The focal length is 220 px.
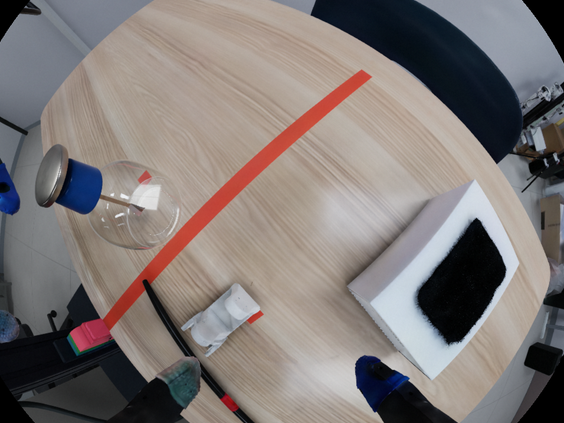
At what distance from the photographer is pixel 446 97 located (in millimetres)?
287

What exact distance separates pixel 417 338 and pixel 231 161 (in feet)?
0.851

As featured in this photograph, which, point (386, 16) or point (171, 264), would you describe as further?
point (386, 16)

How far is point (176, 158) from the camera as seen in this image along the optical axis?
0.843ft

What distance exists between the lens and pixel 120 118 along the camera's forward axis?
27.9cm

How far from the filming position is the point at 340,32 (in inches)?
11.08

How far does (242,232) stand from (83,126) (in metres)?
0.395

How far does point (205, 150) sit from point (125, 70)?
0.302 m

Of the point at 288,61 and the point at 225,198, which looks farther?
the point at 288,61

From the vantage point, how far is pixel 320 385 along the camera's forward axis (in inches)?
7.96

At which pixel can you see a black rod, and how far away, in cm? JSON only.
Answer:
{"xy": [206, 379], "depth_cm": 19.9}

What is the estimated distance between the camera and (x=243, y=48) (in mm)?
284

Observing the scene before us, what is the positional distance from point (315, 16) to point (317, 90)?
229mm

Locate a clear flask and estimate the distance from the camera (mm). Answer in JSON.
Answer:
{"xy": [157, 213], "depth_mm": 186}

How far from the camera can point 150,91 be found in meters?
0.283

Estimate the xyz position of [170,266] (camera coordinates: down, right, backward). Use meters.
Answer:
(0.066, -0.131, -0.235)

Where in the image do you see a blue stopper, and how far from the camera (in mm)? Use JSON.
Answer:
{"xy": [67, 173], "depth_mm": 106}

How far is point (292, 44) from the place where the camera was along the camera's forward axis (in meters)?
0.280

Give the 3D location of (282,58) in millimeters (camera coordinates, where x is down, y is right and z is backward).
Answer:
(-225, 3, -275)

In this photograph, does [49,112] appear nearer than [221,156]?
No
